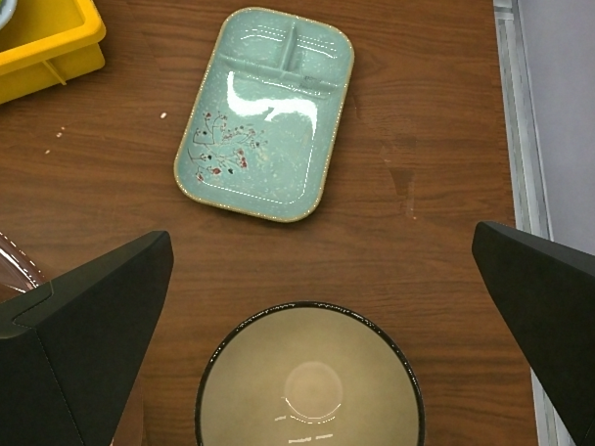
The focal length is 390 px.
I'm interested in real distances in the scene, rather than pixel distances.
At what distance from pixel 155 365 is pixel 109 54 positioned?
306mm

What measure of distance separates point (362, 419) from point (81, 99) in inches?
14.88

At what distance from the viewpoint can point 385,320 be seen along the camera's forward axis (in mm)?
352

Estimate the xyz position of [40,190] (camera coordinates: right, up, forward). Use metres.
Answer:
(-0.231, 0.029, 0.364)

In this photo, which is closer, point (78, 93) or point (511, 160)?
point (78, 93)

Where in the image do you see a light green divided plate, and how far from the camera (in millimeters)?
(264, 85), 399 millimeters

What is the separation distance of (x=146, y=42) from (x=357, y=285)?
32.6cm

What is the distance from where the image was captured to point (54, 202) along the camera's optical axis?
362mm

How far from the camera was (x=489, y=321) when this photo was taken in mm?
358

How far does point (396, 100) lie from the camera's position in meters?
0.414

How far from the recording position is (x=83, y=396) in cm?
7.2

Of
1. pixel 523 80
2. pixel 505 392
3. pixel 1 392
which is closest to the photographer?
pixel 1 392

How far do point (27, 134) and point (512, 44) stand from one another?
0.529 m

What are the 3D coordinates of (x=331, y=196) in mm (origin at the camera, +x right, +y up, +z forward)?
(33, 26, 381)

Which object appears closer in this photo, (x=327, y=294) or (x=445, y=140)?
(x=327, y=294)

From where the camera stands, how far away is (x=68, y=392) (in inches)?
2.69

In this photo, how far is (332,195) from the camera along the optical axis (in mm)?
381

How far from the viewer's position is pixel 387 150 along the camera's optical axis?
1.304ft
